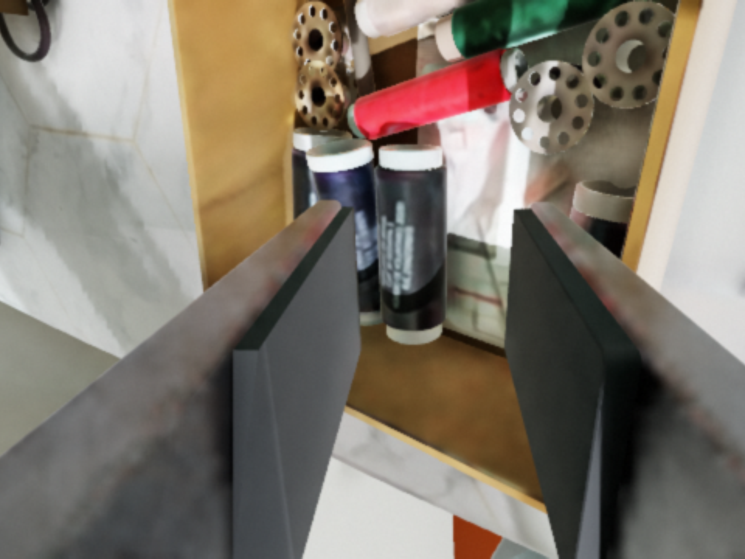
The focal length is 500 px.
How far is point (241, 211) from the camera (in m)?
0.155
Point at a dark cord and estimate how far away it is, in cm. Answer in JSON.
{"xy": [30, 58], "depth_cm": 24.7}
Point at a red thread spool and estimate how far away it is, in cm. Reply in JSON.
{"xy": [460, 81], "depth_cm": 12.6}
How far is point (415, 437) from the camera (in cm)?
12.4
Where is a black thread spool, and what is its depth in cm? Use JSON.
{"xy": [408, 219], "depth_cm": 13.8}
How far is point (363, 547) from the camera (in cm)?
107.2
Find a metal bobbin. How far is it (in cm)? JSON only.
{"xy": [629, 33], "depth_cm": 10.4}
